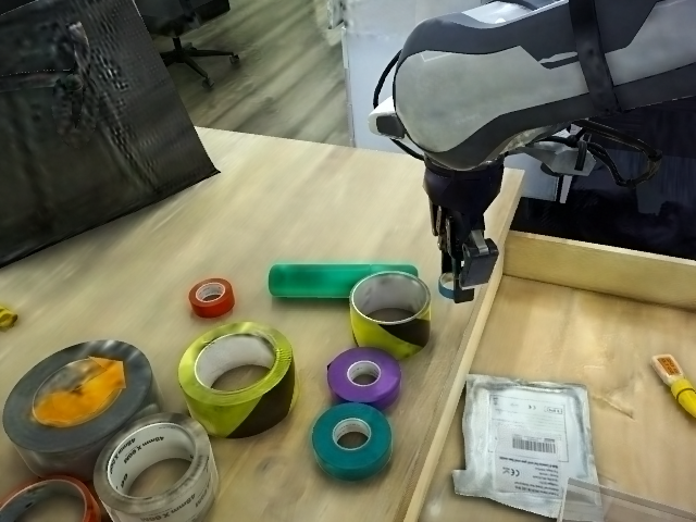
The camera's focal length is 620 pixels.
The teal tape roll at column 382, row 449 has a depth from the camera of 0.54 m.
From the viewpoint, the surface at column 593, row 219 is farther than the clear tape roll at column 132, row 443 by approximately 1.76 m.
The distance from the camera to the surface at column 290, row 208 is 0.90 m.
